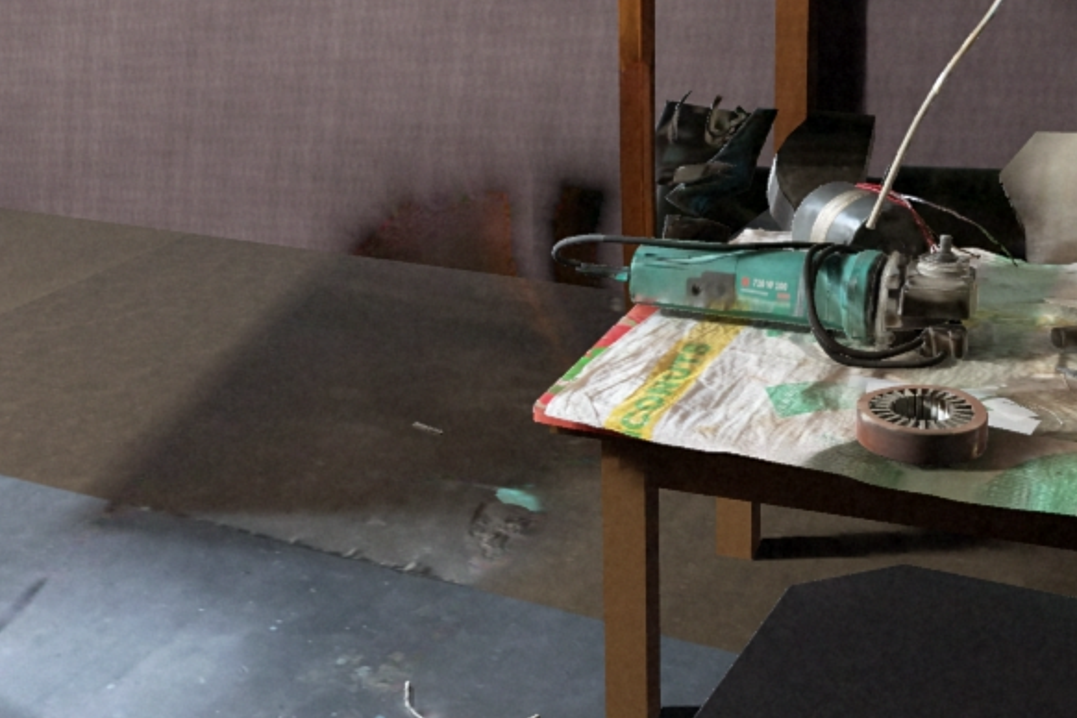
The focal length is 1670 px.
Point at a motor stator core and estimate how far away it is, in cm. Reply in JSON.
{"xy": [879, 428], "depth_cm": 117.1}
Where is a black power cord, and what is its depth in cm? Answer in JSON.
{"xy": [940, 339], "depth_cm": 135.3}
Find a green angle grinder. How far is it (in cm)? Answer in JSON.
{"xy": [911, 293], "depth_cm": 135.9}
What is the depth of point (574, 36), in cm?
241.8
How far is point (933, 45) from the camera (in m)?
2.170
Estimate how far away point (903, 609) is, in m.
1.078
